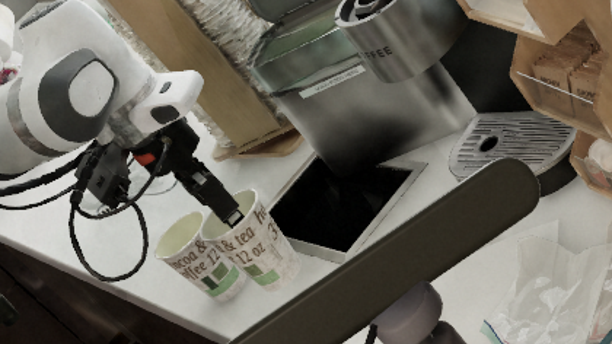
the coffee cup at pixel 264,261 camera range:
1.4 m
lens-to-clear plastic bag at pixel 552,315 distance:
1.1 m
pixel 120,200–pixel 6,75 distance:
1.5 m
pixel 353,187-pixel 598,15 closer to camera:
Pixel 598,15
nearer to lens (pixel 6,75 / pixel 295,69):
Pixel 295,69
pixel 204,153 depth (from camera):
2.1 m
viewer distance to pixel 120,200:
1.3 m
